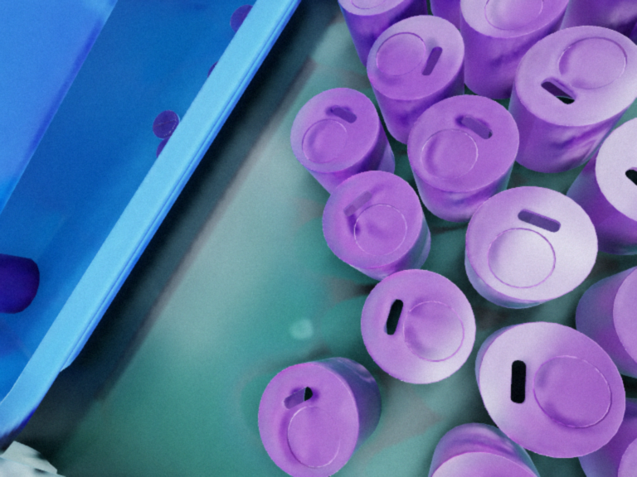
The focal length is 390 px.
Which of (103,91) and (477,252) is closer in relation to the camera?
(477,252)

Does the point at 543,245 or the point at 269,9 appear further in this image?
the point at 269,9

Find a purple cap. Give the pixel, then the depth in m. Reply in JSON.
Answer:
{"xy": [433, 355], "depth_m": 0.092}

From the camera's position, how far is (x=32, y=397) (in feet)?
0.423

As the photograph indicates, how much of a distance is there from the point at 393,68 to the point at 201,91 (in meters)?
0.065

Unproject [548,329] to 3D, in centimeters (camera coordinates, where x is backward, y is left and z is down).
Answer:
(-8.5, -5.0, 2.0)

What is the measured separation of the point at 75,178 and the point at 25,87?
0.307 ft

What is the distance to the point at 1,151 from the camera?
0.368 ft

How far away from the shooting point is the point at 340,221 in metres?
0.108

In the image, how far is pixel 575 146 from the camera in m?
0.103

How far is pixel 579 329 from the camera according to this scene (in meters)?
0.106

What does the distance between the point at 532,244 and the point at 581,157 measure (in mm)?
40

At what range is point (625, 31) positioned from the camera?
0.342 feet

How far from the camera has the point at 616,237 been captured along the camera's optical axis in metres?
0.097

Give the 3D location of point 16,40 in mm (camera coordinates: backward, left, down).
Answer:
(-98, 76, -50)

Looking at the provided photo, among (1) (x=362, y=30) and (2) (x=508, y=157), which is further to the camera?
(1) (x=362, y=30)

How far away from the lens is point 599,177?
8.9cm
